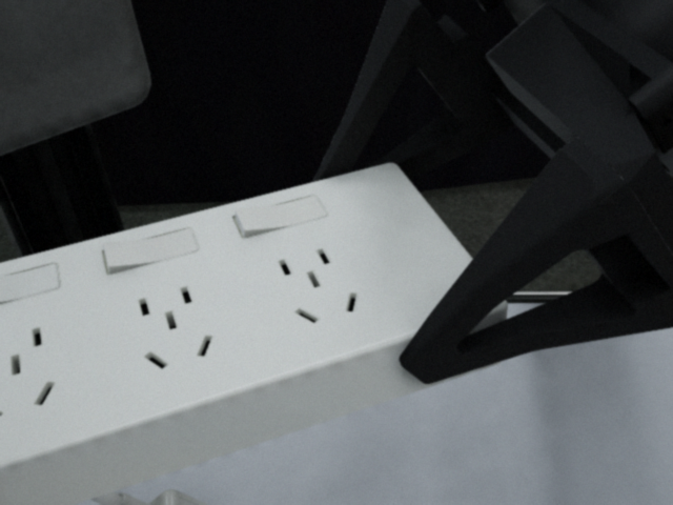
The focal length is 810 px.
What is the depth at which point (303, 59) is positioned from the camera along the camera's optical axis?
4.863ft

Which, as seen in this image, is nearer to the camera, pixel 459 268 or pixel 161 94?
pixel 459 268

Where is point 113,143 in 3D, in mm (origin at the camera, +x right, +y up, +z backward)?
(-453, 221, -1641)

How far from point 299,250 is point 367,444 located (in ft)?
0.79

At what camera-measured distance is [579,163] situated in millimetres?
191

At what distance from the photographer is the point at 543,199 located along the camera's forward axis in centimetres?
19.7

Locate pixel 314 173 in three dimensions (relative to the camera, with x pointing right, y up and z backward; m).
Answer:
(-0.044, 0.162, -1.655)

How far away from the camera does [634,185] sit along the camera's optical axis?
0.605ft

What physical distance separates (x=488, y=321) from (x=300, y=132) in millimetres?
1384

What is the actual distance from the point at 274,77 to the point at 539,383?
114.3 cm

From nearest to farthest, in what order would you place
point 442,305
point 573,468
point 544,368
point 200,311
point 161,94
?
point 442,305 < point 200,311 < point 573,468 < point 544,368 < point 161,94

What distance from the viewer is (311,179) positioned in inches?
65.62

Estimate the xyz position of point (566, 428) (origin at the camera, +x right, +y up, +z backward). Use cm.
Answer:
(13.1, -10.1, -46.3)

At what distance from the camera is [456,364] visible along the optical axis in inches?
9.08

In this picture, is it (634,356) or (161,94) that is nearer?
(634,356)

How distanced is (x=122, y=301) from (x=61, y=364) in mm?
28

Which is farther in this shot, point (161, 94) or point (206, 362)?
point (161, 94)

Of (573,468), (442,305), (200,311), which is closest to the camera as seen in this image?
(442,305)

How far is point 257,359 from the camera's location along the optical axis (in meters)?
0.22

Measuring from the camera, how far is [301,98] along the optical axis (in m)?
1.53

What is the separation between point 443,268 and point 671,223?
0.07 metres

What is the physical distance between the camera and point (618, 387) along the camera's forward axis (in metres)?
0.48

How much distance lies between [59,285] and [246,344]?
6.8cm
